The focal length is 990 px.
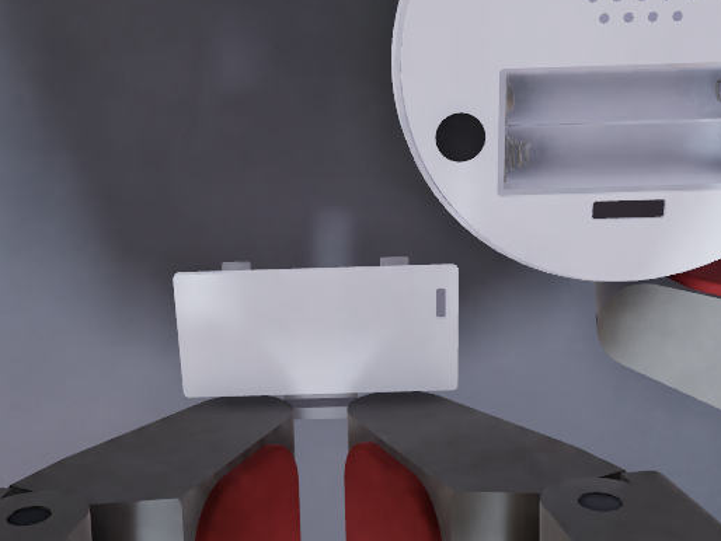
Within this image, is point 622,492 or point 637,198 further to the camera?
point 637,198

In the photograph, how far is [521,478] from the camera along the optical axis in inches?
5.81

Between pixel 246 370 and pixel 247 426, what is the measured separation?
0.044 feet

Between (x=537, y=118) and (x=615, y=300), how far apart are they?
4.0 cm

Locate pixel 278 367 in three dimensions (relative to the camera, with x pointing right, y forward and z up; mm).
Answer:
(-15, 180, -18)

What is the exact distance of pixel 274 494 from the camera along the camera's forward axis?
0.165 meters

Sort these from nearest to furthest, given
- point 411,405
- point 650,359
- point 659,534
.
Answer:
point 659,534
point 411,405
point 650,359

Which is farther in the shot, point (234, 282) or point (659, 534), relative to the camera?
point (234, 282)

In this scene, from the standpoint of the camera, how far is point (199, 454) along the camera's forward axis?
15.8 cm

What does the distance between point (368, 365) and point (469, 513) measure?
0.043m

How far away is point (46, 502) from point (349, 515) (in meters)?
0.055

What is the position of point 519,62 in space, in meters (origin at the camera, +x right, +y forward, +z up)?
(0.029, 0.181, 0.038)

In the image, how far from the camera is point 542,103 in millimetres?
195

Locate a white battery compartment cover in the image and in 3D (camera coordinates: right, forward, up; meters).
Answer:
(309, 328), at (-0.009, 0.178, -0.010)

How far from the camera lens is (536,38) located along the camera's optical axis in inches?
7.05

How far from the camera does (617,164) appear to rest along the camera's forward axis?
0.653 feet

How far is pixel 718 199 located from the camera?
19.0cm

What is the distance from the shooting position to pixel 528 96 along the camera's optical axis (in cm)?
19.5
